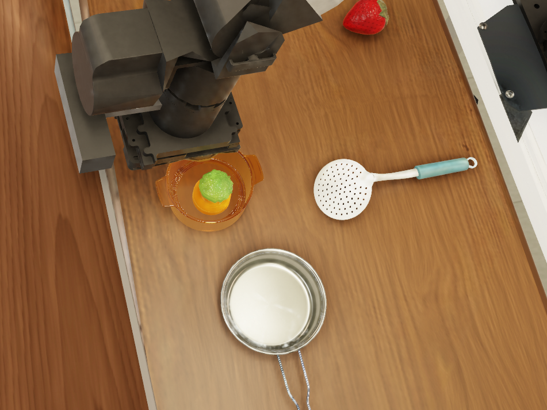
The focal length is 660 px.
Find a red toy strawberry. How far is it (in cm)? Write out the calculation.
Pixel: (375, 12)
Edges: (353, 32), (383, 2)
Apparent size = sqrt((383 - 353)^2 + (32 - 2)^2) = 42 px
True size ≈ 4.3 cm
Distance = focal length * true size / apparent size = 660 * 4.3 / 42 = 67.6 cm
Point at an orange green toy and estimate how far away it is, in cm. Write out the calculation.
Pixel: (215, 185)
Edges: (194, 187), (230, 197)
Apparent size = sqrt((230 - 194)^2 + (197 - 187)^2) = 37 px
True size ≈ 3.7 cm
Distance = focal length * true size / apparent size = 660 * 3.7 / 37 = 66.0 cm
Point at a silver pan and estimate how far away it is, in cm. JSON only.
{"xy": [278, 309], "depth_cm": 62.2}
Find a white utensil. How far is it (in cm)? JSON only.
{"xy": [438, 169], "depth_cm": 65.4}
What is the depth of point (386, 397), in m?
0.598
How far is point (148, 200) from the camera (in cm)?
65.7
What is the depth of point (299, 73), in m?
0.707
